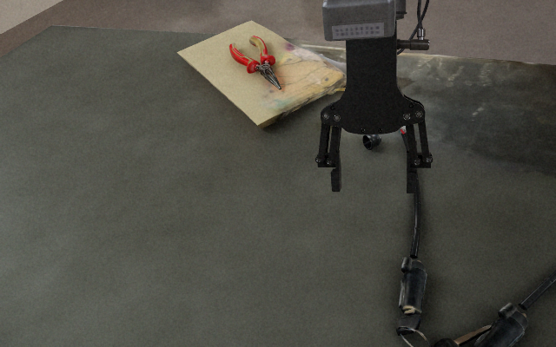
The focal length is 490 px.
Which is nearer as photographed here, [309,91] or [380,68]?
[380,68]

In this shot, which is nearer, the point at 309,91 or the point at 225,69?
the point at 309,91

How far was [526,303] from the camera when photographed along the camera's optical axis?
38.8 centimetres

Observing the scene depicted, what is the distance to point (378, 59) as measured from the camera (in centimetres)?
41.3

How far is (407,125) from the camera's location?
0.42 meters

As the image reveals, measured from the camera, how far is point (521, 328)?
14.62 inches

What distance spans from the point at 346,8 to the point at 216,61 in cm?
54.0

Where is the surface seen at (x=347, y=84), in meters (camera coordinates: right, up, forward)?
(0.061, 0.077, 0.425)

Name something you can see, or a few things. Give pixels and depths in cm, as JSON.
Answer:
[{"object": "red handled pliers", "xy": [268, 72], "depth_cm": 72.6}, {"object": "black key switch", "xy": [410, 270], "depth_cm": 42.7}]

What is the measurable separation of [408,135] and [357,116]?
4.7 cm

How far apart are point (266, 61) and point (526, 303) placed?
0.50 meters

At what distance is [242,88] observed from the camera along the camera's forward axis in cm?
72.3

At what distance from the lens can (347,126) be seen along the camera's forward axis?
1.422 ft

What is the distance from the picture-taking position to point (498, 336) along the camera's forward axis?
36.9 cm

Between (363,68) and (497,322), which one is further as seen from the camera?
(363,68)

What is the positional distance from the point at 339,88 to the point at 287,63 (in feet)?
0.34

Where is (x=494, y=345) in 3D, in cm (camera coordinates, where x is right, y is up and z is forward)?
(16.2, -12.9, 36.5)

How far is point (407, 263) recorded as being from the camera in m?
0.43
